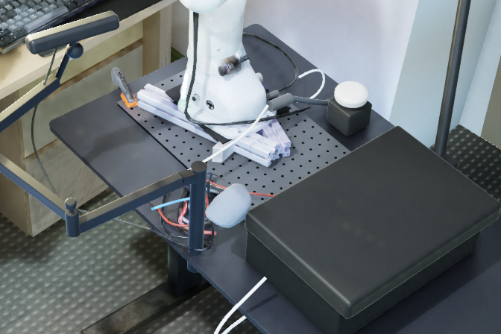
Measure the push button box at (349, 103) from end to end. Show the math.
Actual span ≈ 11.8 cm
Edge pixels: (346, 135), (352, 81)
Span in pixels = √((352 − 346)² + (135 − 81)²) = 54 px
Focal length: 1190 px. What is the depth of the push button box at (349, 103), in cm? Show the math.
Depth = focal length × actual span ÷ span in pixels = 1190 × 11.8 ÷ 54 = 260.0 cm
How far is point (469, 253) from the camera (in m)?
2.363
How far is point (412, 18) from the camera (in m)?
3.053
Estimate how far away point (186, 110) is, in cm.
245.9
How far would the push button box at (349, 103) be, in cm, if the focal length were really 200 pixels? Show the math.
Depth = focal length × actual span ÷ span in pixels = 200 × 11.8 ÷ 54 = 43.7 cm
